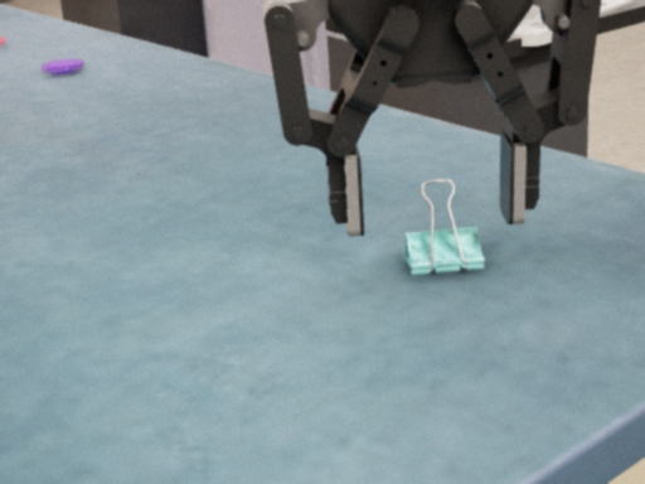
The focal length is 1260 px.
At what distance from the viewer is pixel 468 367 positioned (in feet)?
1.550

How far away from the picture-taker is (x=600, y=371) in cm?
46.3

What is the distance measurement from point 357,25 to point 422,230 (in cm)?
12.5

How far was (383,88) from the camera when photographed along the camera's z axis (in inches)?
20.23

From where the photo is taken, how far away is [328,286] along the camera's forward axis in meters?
0.546

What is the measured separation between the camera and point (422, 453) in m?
0.421

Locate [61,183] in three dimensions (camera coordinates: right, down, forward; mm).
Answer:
(-143, -32, 692)

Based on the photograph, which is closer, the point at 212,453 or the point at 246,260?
the point at 212,453

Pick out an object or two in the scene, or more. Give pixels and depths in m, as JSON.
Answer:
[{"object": "teal binder clip", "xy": [421, 246], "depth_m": 0.554}]

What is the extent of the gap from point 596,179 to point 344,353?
217 mm

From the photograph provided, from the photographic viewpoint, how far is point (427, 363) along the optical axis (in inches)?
18.78

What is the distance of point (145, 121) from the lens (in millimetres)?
788

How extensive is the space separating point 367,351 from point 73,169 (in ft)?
0.934

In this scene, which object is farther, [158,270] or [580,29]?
[158,270]

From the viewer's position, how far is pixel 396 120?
2.485 ft

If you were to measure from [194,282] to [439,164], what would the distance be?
0.593 ft

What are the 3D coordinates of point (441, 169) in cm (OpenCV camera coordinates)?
(6.3, -3.9, 67.3)

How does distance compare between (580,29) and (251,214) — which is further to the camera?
(251,214)
